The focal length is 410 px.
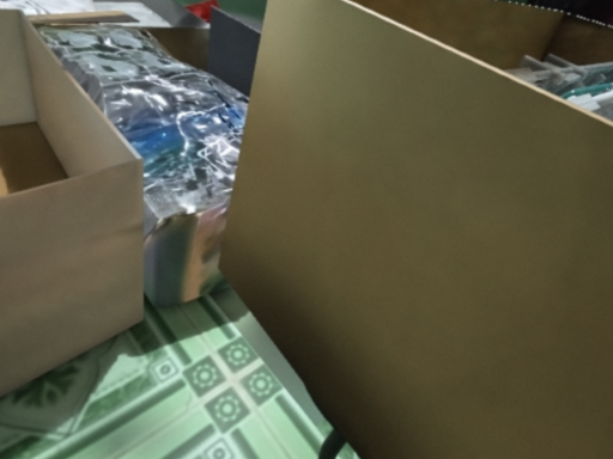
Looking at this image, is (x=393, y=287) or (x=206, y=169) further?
(x=206, y=169)

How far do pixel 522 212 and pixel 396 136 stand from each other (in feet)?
0.138

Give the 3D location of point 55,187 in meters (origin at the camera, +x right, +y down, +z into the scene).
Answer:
(-0.194, -0.033, 0.309)

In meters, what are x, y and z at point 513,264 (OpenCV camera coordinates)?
(0.054, 0.009, 0.112)

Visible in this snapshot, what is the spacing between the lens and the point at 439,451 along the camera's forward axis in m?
0.151

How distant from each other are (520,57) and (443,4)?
0.130m

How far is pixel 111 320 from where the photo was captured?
462mm

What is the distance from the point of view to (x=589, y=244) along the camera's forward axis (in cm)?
9.7

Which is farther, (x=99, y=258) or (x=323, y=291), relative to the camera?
(x=99, y=258)

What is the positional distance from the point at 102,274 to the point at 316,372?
295mm

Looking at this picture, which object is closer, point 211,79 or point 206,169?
point 206,169

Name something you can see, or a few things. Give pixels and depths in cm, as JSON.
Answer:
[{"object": "long white runner", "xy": [607, 106], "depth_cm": 18.2}]

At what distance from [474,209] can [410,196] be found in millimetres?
21

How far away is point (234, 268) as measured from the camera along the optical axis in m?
0.234

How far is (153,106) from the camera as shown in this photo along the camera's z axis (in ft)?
1.662

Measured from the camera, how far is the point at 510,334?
11.9cm

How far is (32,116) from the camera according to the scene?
0.671 metres

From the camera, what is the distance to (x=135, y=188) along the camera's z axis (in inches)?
14.64
